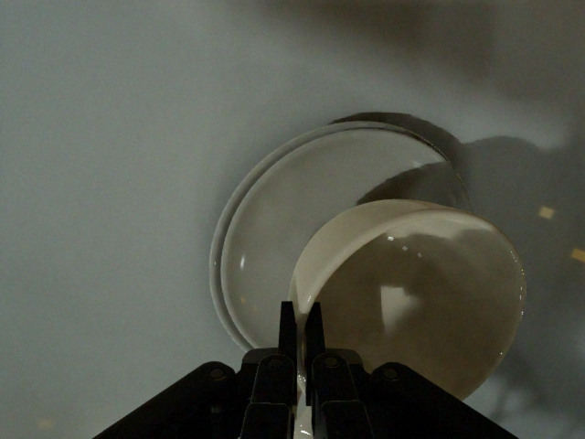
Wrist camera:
- How do the point at x=406, y=76 and the point at x=307, y=311 compare, which is closer to the camera? Answer in JSON.
- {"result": "point at x=307, y=311"}
- If I'm looking through this camera, how far away is the point at x=507, y=18? (in centimetres) Answer in JSON.
- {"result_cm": 25.4}
- Which is more close to camera, the point at x=136, y=300 or the point at x=55, y=37? Answer in JSON.
- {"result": "point at x=55, y=37"}
- Does the point at x=542, y=240 appear closer to the camera than the point at x=286, y=347 in this picture? Answer in JSON.
- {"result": false}
- Say how far the point at x=507, y=18 is from the point at x=136, y=300. (in centimetres) Answer in JSON.
- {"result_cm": 25.8}
